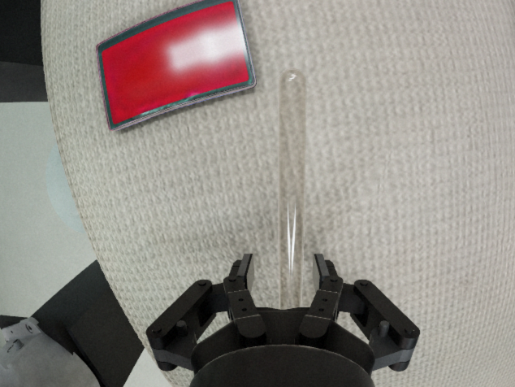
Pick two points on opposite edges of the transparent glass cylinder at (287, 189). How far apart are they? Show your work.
Actual size ≈ 1.9 cm
Edge pixels: (277, 189), (305, 189)
Size in the image = 305 − 277 = 28 px
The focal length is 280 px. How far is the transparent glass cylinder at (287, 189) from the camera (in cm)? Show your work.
Depth = focal length × actual size ÷ size in the image = 280 × 1.9 ÷ 28 = 19.0 cm
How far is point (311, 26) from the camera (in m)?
0.17
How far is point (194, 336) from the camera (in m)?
0.13
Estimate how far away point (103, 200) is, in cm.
21.4
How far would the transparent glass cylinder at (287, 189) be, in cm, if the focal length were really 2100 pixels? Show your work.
Depth = focal length × actual size ÷ size in the image = 2100 × 1.9 ÷ 28 = 142.5 cm
